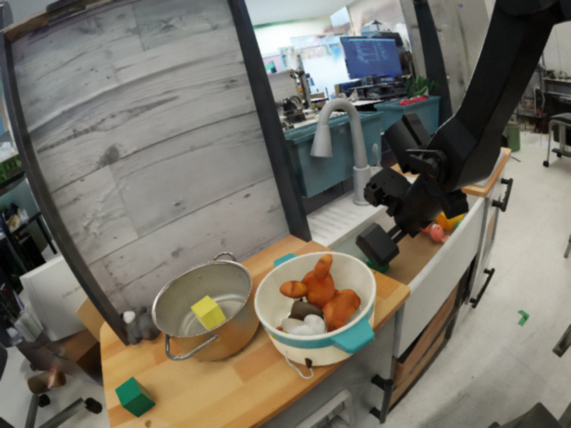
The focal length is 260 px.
Operator: How far does the camera sit from point [159, 21], in centimeters?
Robot: 26.3
Operator: For this image, is point [519, 398] less than 20 cm away from the camera?
Robot: Nope
Operator: How far does the grey plush toy at [137, 321] lie from the point of view of this shot, in centimeters?
Robot: 30.5
Operator: depth check: the silver pot at [171, 316] vs the tap spout at [320, 143], which is farther
Robot: tap spout
Operator: At what distance from the camera does the radish at [407, 101] appear, in centimeters?
Robot: 63.3
Operator: Give me the range from the camera to the green cube at [128, 393]. Use centimeters.
Robot: 19.8
